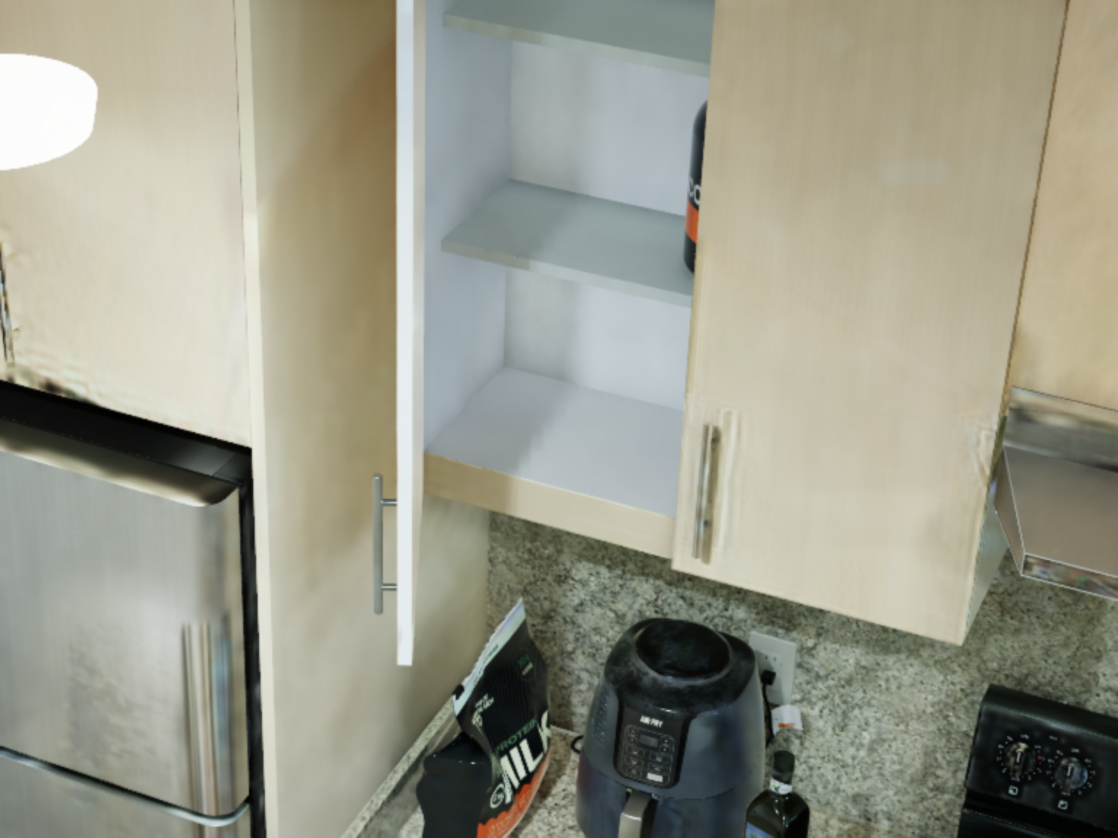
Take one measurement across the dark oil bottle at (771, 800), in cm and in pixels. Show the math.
Real size ≈ 7.7 cm
Edge pixels: (751, 800), (805, 800)
Apparent size = 805 - 751 = 54 px
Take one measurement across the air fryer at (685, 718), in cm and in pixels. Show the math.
Real size ≈ 26.4 cm
Edge pixels: (654, 794), (723, 631)
Apparent size = √((723 - 654)² + (794 - 631)²) = 177 px
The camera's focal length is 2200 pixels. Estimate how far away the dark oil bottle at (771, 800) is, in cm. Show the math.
Depth = focal length × real size / apparent size = 2200 × 7.7 / 54 = 313.7 cm
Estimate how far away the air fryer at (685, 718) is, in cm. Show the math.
Depth = focal length × real size / apparent size = 2200 × 26.4 / 177 = 328.1 cm
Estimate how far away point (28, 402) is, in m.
2.87
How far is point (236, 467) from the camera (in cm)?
274.7
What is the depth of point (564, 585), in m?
3.48
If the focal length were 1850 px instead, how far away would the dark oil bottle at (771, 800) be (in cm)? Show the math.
Depth = focal length × real size / apparent size = 1850 × 7.7 / 54 = 263.8 cm
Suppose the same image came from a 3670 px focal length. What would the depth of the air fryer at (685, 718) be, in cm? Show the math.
Depth = focal length × real size / apparent size = 3670 × 26.4 / 177 = 547.4 cm
